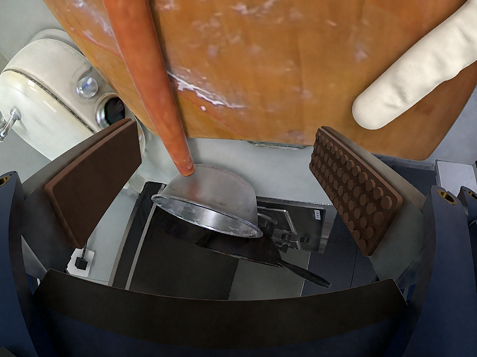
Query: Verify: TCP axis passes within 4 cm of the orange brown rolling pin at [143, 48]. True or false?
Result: False.
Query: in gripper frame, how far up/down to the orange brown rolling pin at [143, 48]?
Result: Up by 5.4 cm.
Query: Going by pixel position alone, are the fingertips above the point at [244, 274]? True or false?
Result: True.
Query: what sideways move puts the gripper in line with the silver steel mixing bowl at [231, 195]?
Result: Right by 0.1 cm.
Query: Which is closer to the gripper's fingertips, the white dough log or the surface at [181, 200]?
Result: The white dough log.
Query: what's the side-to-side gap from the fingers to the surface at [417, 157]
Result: Right by 22.2 cm.
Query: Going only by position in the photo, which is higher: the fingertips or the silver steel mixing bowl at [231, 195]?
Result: The fingertips.
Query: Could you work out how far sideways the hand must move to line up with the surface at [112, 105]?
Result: Left by 15.9 cm.
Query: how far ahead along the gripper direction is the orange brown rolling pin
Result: 7.1 cm.
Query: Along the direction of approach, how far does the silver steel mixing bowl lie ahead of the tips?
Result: 20.4 cm.
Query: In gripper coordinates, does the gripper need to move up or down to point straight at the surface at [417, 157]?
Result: Down.
